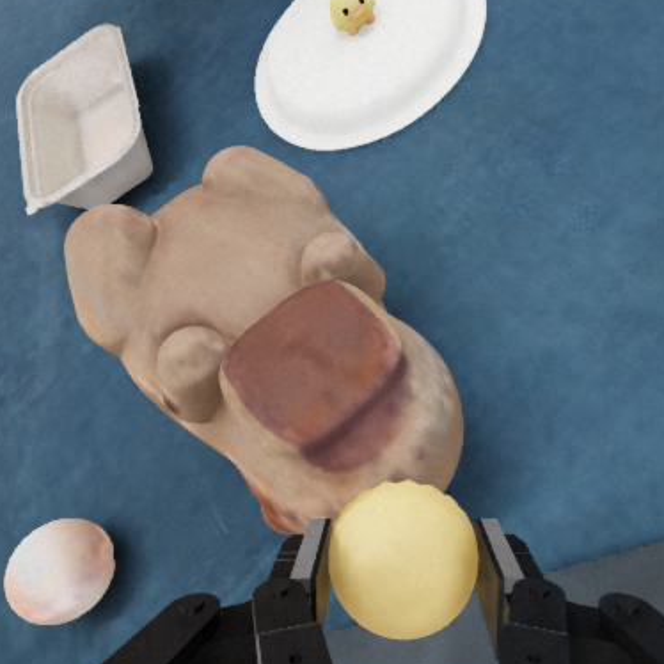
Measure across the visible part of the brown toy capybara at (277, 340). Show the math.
True size ≈ 11.6 cm
Edges: (176, 421), (376, 262)
Apparent size = √((376 - 176)² + (421 - 262)²) = 256 px
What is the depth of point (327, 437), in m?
0.20
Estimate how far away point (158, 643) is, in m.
0.11
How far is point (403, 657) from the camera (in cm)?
27.2
